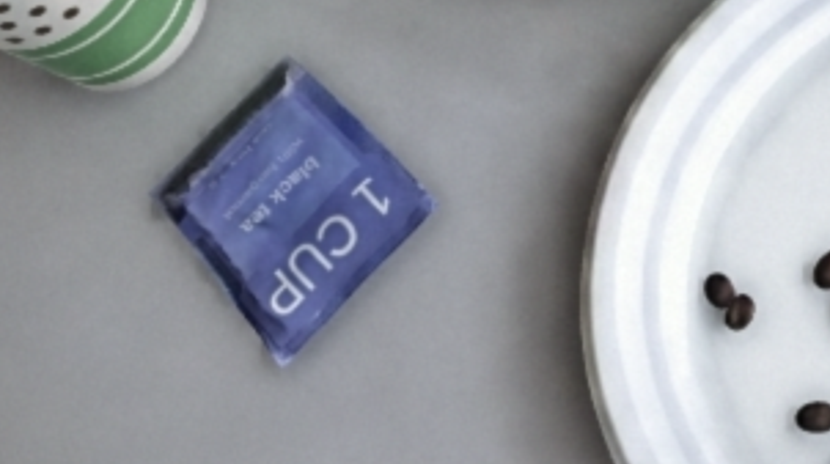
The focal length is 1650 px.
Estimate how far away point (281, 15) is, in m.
0.544
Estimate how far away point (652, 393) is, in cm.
43.1
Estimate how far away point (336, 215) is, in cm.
49.8
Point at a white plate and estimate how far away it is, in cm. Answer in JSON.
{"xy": [704, 152], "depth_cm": 46.1}
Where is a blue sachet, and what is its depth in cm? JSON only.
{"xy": [281, 149], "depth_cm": 51.1}
